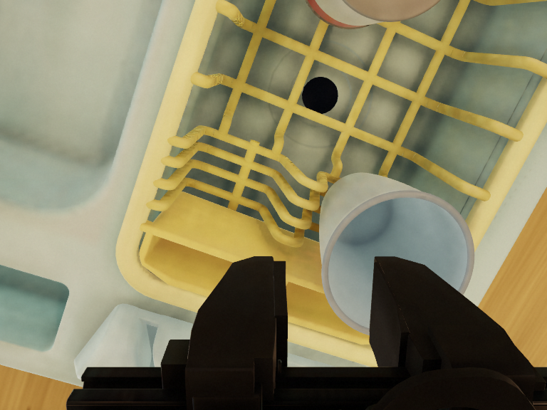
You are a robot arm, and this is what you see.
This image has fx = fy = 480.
To land the fingertips on the spot at 294,162, translate the gripper 4 mm left, 13 mm up and 113 mm forward.
For pointing at the spot at 476,160, the required shift in the wrist image is up.
In the left-right direction, the yellow dish rack at 177,253 is displaced from the claw by 54 mm left.
Looking through the camera, the yellow dish rack at 177,253 is about 197 mm away.
The lateral shift required before the jaws line up with the spot at 476,160 is 69 mm right.
The separation between the fingertips and the spot at 311,92 measures 148 mm.
The forward distance from the fingertips along the gripper's axis to the spot at 476,160 is 77 mm.
